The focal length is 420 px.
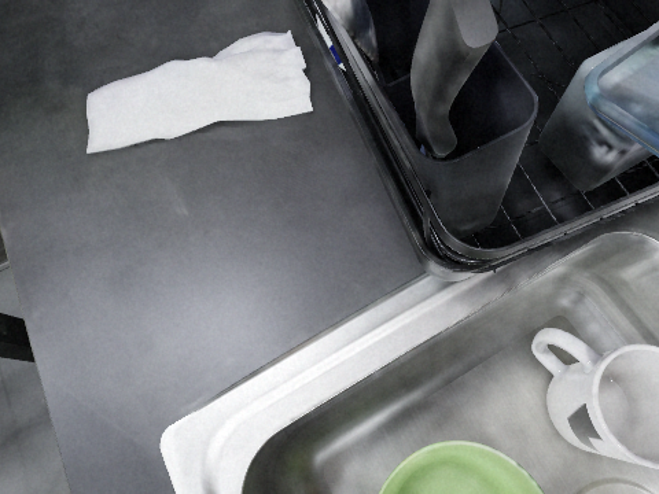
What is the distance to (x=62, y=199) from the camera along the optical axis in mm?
372

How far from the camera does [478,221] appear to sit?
9.78 inches

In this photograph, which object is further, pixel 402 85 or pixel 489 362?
pixel 489 362

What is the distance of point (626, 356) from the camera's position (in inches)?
12.83

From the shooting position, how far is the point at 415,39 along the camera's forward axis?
27.7cm

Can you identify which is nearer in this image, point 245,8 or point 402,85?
point 402,85

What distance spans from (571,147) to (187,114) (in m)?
0.32

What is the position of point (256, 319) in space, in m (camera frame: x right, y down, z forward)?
(-0.053, 0.053, 0.315)

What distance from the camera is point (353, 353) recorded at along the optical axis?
0.30 m

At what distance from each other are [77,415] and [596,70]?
0.39 meters

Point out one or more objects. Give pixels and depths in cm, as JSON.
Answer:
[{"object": "white mug", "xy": [600, 395], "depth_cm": 37.5}, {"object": "grey utensil", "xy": [448, 34], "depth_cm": 6.2}, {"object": "white folded towel", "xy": [192, 87], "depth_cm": 39.1}]

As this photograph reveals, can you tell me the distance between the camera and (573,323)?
41.0cm

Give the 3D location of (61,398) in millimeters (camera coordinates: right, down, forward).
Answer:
(-185, 105, 309)

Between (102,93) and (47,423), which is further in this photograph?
(47,423)

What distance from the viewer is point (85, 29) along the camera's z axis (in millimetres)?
447

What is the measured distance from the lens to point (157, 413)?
0.977 ft

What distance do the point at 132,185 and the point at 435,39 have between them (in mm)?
352

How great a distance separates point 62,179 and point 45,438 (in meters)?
1.07
